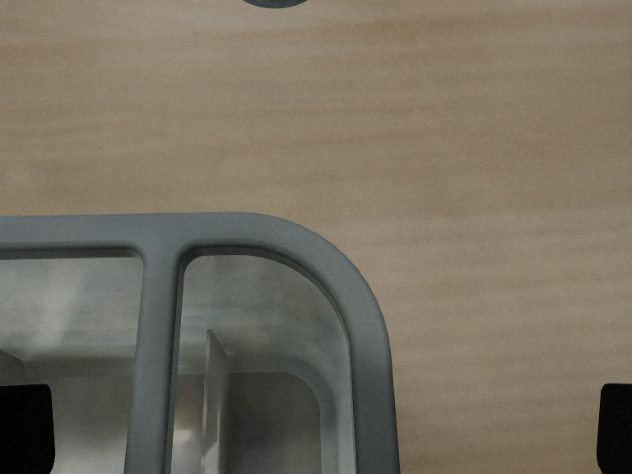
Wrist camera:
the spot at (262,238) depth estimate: 0.093 m
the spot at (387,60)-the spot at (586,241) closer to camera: the spot at (586,241)
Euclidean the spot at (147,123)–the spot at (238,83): 0.043 m
